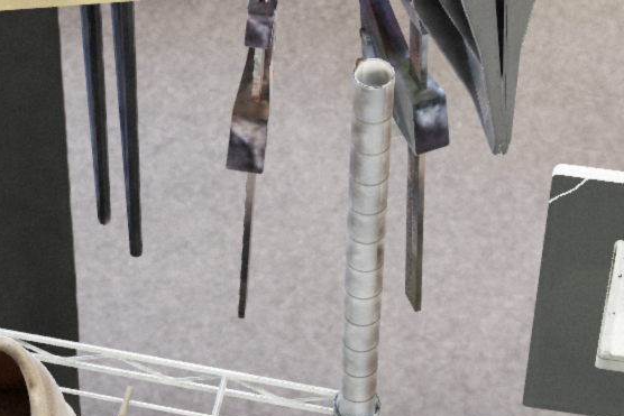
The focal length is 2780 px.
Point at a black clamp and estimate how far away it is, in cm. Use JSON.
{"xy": [241, 150], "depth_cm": 165.0}
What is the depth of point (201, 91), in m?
2.63
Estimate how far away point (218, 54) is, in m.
2.66
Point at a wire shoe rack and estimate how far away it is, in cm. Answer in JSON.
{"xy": [364, 178], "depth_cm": 150.8}
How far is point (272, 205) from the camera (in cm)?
254.5
